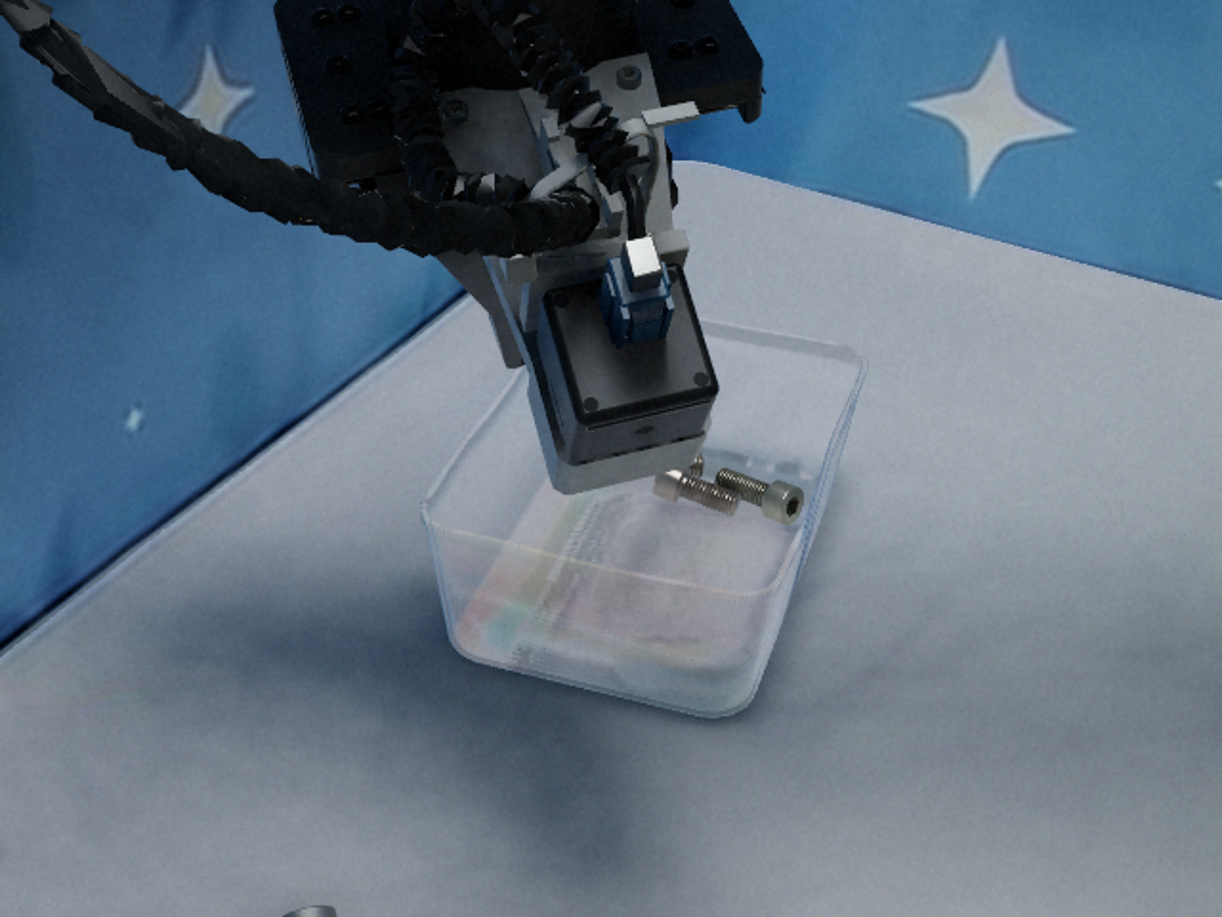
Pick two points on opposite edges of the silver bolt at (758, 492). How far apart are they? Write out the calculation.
True size: about 3.0 cm
Edge pixels: (716, 476), (801, 510)
Size in pixels = sqrt((801 - 716)^2 + (510 - 476)^2) = 92 px
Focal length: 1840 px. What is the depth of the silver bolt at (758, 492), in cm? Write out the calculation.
Distance = focal length * true size / size in pixels = 1840 * 3.0 / 92 = 60.0 cm
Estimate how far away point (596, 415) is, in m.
0.351
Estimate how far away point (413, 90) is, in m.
0.379
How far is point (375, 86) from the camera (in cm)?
40.9
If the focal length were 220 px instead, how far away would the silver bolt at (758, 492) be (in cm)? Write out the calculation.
Distance = focal length * true size / size in pixels = 220 * 3.0 / 92 = 7.2 cm
